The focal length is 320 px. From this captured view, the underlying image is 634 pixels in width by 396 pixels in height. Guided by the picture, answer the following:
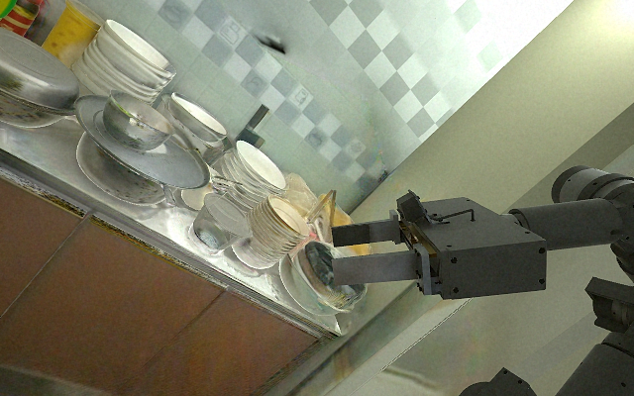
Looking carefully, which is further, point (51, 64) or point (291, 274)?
point (291, 274)

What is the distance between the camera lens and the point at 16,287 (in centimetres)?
76.4

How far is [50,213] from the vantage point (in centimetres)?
69.4

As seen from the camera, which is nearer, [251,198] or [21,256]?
[21,256]

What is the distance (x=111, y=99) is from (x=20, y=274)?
474 mm

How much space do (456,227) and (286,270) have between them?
2.572 ft

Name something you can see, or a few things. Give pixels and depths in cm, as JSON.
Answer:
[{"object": "clear tub", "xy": [216, 234], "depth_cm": 82.8}, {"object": "round grey dish", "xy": [160, 165], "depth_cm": 77.7}, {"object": "small steel bowl", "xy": [153, 137], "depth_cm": 71.1}, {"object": "white plate", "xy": [254, 166], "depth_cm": 115.7}]

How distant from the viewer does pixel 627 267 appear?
1.278 feet

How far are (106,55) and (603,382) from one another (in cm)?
120.2

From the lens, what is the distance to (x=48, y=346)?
872 mm

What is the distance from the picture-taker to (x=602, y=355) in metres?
0.45

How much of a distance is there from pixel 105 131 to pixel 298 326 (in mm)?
776

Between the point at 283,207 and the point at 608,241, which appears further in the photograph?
the point at 283,207

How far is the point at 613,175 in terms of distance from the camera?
0.34 meters

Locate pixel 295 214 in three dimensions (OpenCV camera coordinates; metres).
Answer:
(-0.071, 0.054, 1.063)

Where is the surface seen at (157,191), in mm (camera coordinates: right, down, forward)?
(-387, -16, 774)

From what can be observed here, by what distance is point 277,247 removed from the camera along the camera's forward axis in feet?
3.04

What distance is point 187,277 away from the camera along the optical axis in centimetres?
85.8
